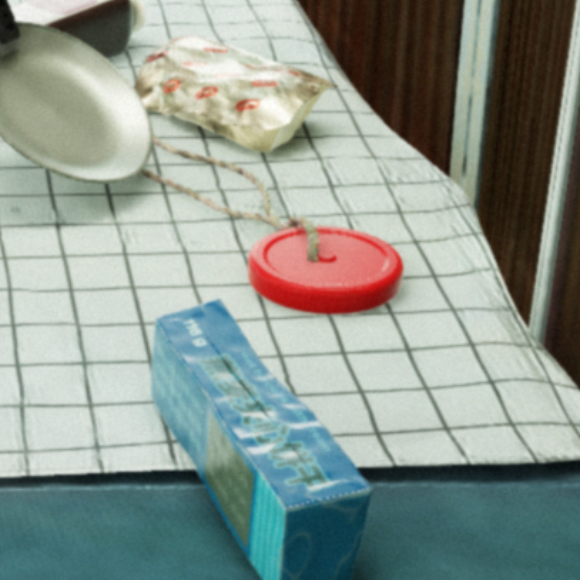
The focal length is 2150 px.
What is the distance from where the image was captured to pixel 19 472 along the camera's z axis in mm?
1081

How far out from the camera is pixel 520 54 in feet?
4.988

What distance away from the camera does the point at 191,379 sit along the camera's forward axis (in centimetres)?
108.7

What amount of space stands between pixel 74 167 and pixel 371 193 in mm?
196

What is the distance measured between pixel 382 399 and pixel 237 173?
1.028ft

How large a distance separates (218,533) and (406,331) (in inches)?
9.39

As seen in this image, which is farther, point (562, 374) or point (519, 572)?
point (562, 374)

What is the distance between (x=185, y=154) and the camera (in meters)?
1.453

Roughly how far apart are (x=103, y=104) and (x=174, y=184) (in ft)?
0.239

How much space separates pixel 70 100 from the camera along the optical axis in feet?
4.611

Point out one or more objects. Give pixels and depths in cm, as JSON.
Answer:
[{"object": "blue cookie box", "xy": [318, 488], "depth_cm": 98.9}, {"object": "plate", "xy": [67, 107], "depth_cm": 139.9}, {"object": "red disc", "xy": [334, 285], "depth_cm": 125.6}, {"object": "silver package", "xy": [247, 107], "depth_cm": 145.9}]

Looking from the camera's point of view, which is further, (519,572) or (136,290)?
(136,290)

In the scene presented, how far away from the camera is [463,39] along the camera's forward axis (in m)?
1.788

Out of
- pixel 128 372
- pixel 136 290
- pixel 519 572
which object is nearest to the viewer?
pixel 519 572

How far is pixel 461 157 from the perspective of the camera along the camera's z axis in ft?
5.991

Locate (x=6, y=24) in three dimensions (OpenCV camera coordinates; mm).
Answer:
(-181, -169, 1381)

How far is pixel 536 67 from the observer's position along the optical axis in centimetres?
141.8

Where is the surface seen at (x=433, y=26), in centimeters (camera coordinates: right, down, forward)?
(12.2, -22.3, 181.8)
